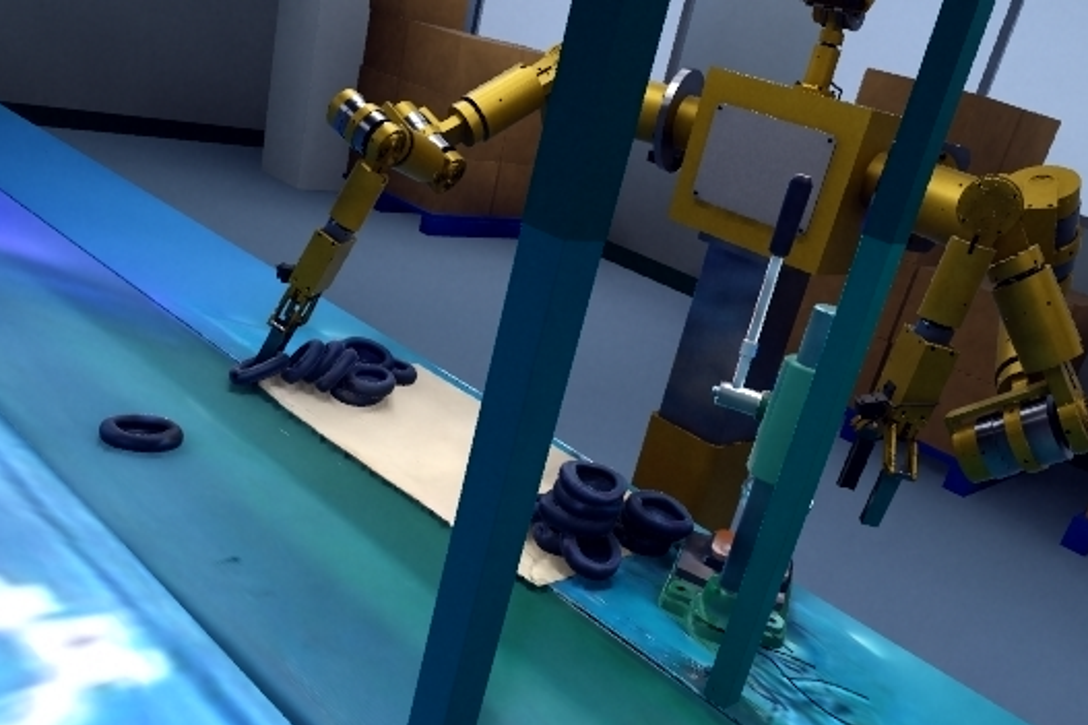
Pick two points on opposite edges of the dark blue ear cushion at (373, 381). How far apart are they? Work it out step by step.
True size ≈ 8.3 cm
Edge pixels: (343, 381), (396, 381)
Size in pixels = 396 - 343 = 53 px
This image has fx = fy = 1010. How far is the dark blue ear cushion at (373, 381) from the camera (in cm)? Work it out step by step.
Depth = focal length * true size / size in pixels = 1010 * 8.3 / 53 = 158.2 cm
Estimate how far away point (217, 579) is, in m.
1.076
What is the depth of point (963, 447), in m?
1.211
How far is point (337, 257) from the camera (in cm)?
149.8
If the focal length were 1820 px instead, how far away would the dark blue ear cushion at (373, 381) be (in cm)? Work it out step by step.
Depth = focal length * true size / size in pixels = 1820 * 8.3 / 53 = 285.0 cm
